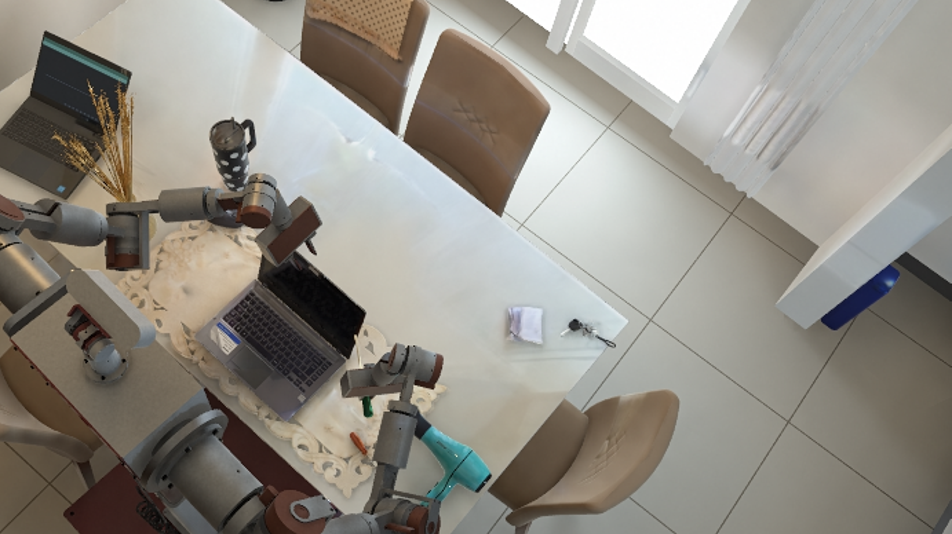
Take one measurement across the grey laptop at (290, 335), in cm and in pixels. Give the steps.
True span ≈ 34.6 cm
Edges: (240, 291), (334, 374)
Apparent span = √((334 - 240)² + (374 - 291)²) = 125 px
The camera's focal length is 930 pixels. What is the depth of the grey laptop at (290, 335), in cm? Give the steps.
Depth = focal length · true span / apparent span = 930 · 34.6 / 125 = 257.4 cm
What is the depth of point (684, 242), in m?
3.607
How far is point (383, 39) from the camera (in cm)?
292.2
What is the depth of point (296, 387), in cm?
242.0
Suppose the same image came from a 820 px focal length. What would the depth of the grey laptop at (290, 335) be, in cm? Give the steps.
Depth = focal length · true span / apparent span = 820 · 34.6 / 125 = 227.0 cm
